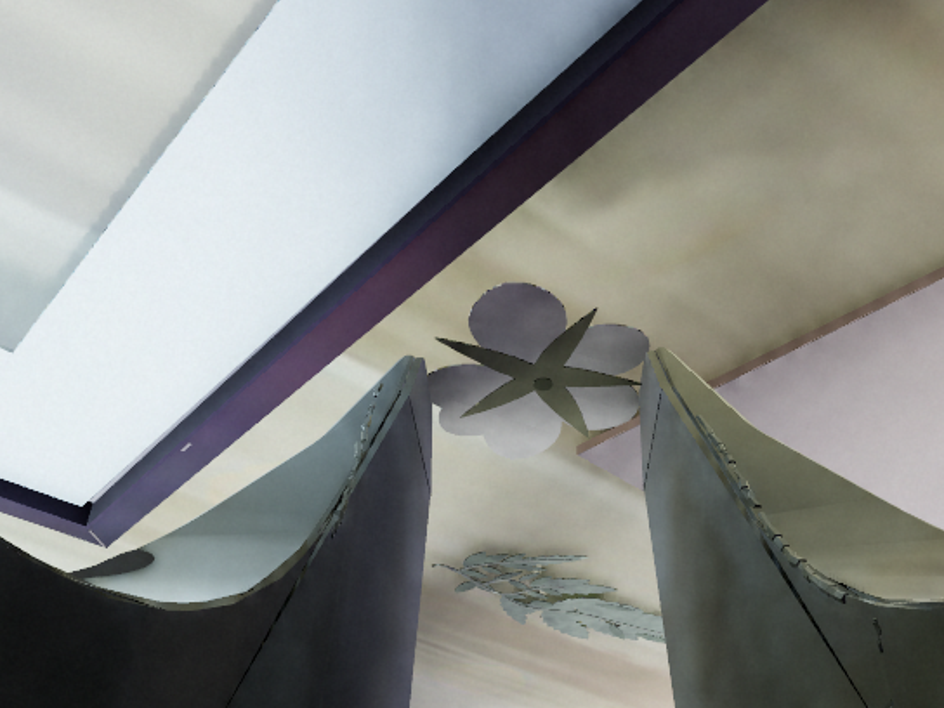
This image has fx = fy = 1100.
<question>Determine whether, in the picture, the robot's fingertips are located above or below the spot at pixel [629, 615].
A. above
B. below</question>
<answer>A</answer>
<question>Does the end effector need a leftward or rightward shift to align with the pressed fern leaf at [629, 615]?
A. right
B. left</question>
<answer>A</answer>
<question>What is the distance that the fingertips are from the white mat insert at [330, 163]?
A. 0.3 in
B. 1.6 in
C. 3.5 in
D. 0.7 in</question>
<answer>B</answer>
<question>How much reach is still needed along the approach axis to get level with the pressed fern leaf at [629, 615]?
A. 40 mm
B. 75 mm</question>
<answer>A</answer>
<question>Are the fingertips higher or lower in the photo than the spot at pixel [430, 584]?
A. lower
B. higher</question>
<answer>B</answer>
